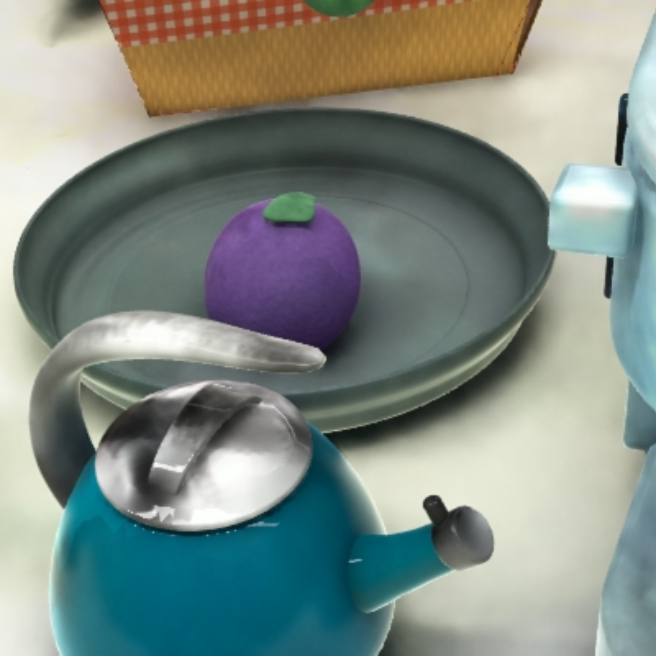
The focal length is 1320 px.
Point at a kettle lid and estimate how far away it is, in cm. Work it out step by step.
Pixel: (184, 460)
Edge pixels: (95, 455), (311, 455)
Apparent span = 311 - 95 = 216 px
Actual span ≈ 7.0 cm
Depth = focal length × actual span / apparent span = 1320 × 7.0 / 216 = 42.8 cm
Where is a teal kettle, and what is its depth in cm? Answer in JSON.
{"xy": [269, 566], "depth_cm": 40.6}
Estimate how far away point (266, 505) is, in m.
0.41
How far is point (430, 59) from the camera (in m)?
0.80
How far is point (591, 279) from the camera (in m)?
0.63
